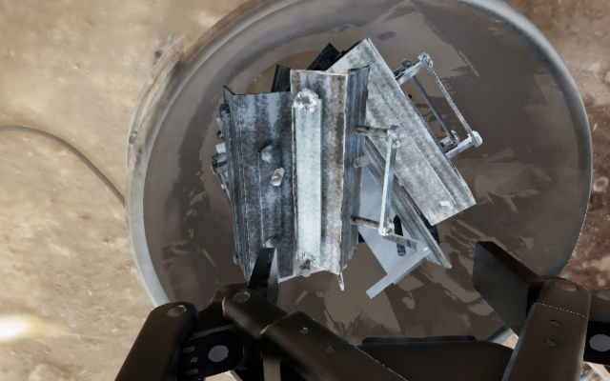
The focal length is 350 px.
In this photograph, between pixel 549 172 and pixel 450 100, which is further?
pixel 450 100

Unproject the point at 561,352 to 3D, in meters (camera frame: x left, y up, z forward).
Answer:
(-0.055, -0.035, 0.075)

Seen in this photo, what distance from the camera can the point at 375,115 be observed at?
294mm

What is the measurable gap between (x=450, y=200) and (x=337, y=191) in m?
0.104

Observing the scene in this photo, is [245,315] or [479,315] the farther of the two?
[479,315]

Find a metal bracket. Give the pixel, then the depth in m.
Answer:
(453, 139), 0.343 m

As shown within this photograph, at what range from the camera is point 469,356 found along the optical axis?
0.084 m

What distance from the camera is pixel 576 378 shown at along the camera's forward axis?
0.068 metres

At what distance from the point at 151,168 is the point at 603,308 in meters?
0.224

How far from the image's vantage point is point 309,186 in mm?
280

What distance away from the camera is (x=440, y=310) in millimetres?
328

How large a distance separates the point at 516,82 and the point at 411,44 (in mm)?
97

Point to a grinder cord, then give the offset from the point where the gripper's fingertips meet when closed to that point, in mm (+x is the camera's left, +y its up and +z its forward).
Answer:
[63,142], offset (346, 92, 290)

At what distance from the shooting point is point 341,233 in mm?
304

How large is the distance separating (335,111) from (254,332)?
194mm

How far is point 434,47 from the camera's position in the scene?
0.283 metres

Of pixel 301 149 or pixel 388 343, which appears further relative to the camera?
pixel 301 149

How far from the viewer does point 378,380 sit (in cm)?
6.9

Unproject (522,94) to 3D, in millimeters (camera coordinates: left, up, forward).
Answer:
(-153, 67, 246)
